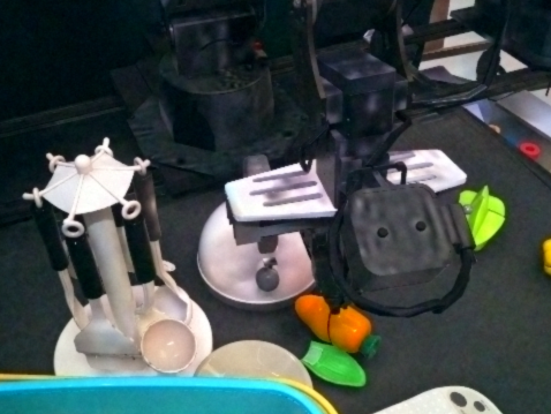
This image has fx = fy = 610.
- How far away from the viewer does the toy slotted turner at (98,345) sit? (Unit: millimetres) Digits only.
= 449
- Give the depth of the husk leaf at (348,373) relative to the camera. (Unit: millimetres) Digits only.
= 511
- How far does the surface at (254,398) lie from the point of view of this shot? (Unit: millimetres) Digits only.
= 362
